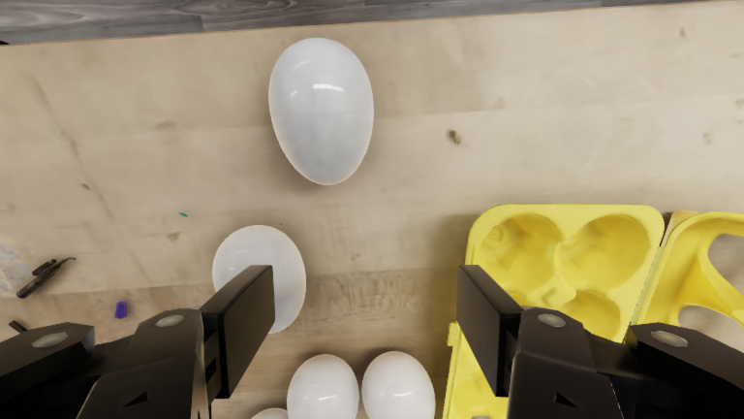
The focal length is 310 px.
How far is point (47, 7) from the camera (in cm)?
92.2
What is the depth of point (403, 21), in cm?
14.8
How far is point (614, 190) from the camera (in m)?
0.181
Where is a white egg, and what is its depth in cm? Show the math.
Pixel: (301, 112)
Edges: (321, 38), (321, 184)
Span in pixels = 184 − 38 = 146 px
Real span ≈ 5.8 cm
Distance = focal length × real span / span in pixels = 310 × 5.8 / 146 = 12.3 cm
